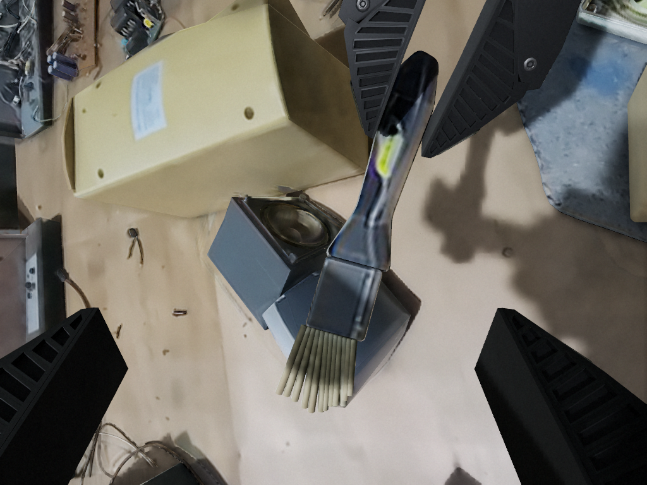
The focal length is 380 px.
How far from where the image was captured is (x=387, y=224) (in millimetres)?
173

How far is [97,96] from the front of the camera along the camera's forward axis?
1.186 ft

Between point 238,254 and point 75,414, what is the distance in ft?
0.851

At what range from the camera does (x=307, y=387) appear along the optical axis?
0.521 ft

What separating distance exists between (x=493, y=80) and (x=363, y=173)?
0.790 ft

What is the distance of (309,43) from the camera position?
313 millimetres

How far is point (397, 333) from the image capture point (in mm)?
327

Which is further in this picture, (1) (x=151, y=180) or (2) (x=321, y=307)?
(1) (x=151, y=180)

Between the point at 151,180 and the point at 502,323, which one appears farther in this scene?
the point at 151,180

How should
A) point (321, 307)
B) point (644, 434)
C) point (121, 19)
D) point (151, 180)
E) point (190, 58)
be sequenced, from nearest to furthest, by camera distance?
1. point (644, 434)
2. point (321, 307)
3. point (190, 58)
4. point (151, 180)
5. point (121, 19)

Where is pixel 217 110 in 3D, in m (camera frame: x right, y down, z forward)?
(-0.078, -0.097, 0.279)

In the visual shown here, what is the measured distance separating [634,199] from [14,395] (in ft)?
1.158

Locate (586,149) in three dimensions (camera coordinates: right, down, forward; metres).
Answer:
(0.207, -0.073, 0.299)

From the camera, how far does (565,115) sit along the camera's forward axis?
0.307 metres

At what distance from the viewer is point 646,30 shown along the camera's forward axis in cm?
27.2

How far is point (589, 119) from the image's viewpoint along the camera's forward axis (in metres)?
0.299

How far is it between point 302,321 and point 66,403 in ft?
0.747
